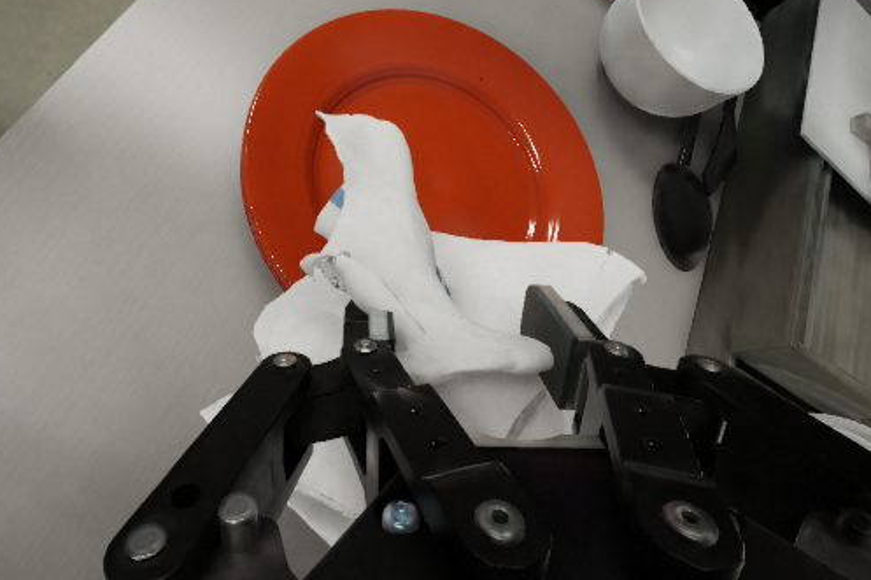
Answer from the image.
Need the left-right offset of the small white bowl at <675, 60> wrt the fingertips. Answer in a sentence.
It comes to 10.4 in to the right.
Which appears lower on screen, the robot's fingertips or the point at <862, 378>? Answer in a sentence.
The point at <862, 378> is lower in the picture.
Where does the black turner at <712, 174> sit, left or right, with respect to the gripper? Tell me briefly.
Right, judging by the image.
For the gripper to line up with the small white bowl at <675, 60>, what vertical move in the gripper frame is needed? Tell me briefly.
Should be 2.8 in up.
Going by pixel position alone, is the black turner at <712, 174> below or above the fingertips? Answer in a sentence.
In the picture, the black turner at <712, 174> is above the fingertips.
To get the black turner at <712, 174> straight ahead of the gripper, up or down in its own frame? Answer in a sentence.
Move down.
